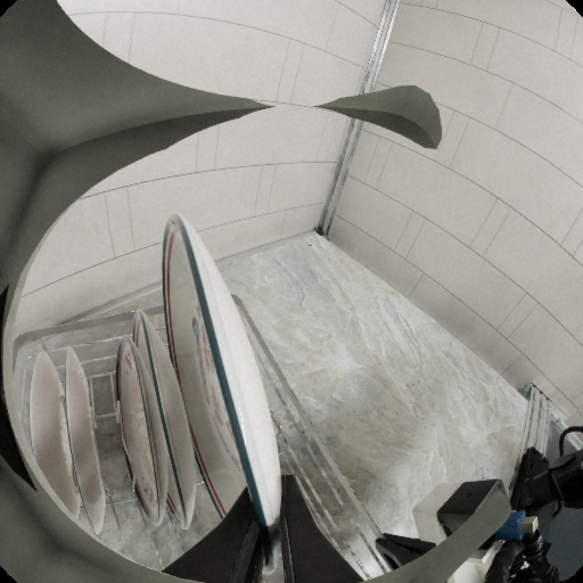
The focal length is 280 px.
Relative to the camera, the dish rack located at (339, 474) is deeper than the white plate located at (73, 391) by 6 centimeters.
The scene depth at the spot at pixel (374, 333) is 50 centimeters.
The extra depth of the spot at pixel (531, 311) over the spot at pixel (367, 527) is 21 centimeters.
The spot at pixel (312, 167) sits deeper in the scene than the spot at pixel (272, 70), by 24 centimeters.
From where the picture was taken, the spot at pixel (43, 249) is about 29 centimeters away.
Measured in 3D, the distance from the white plate located at (73, 391) to the spot at pixel (367, 527) is 35 centimeters.
The spot at pixel (516, 214) sits 42 centimeters from the camera.
